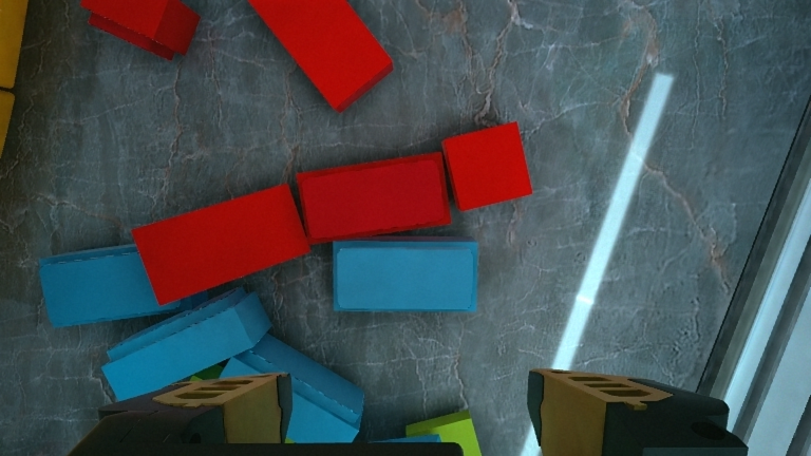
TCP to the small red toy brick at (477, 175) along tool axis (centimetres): 6
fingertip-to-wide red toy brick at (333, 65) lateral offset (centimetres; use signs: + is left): +3
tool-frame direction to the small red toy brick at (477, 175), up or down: up
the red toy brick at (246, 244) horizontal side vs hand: left
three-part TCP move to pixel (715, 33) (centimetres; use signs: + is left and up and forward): -14, +12, +9
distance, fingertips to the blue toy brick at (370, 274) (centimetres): 6
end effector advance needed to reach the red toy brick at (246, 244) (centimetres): 5
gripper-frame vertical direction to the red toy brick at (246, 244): up
